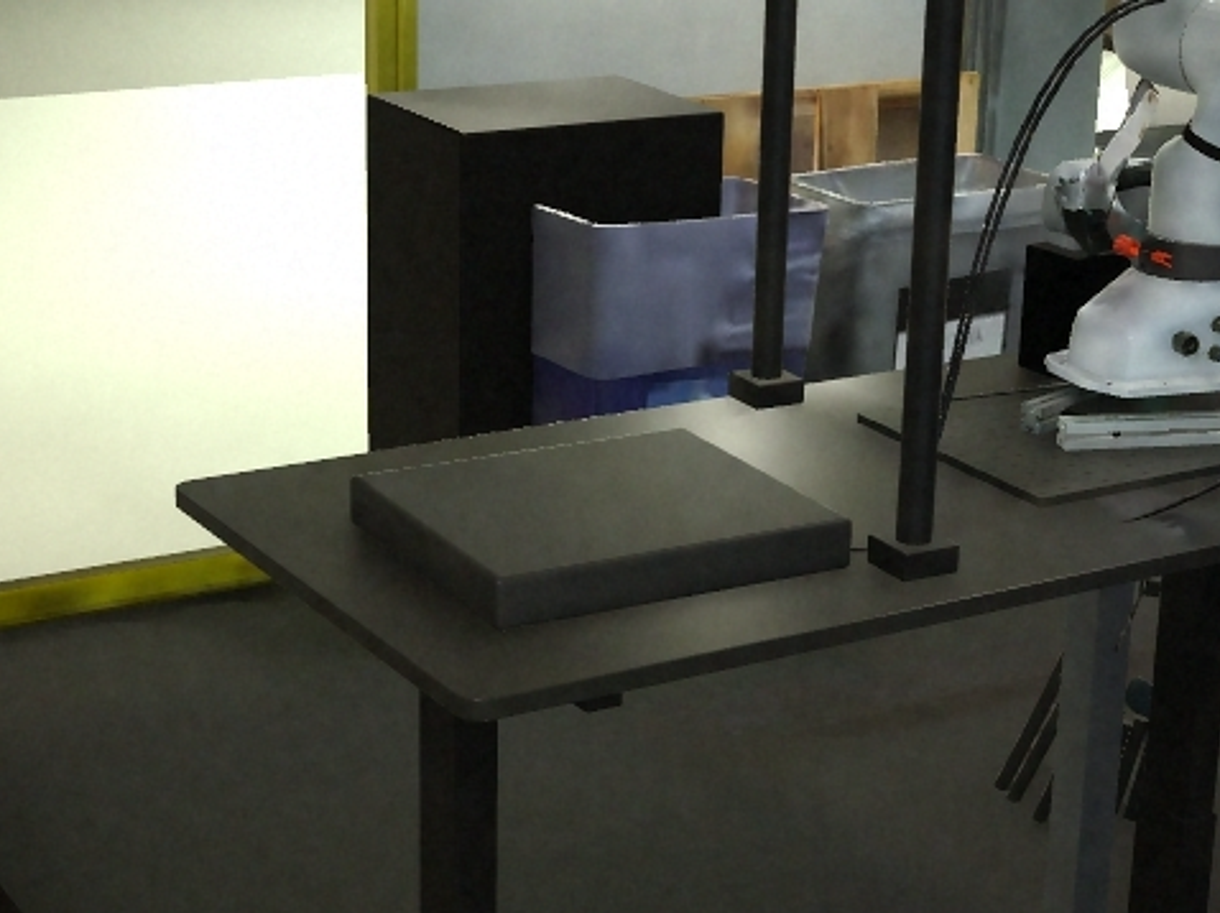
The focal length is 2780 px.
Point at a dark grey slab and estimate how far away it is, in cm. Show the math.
Pixel: (547, 531)
Endpoints: (398, 557), (806, 497)
Apparent size = √((806 - 398)² + (557 - 497)²) = 412 px
Real size ≈ 36.7 cm
Depth = focal length × real size / apparent size = 2780 × 36.7 / 412 = 247.6 cm
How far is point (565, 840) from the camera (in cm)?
416.8
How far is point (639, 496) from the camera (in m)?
2.481
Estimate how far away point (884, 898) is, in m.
4.027
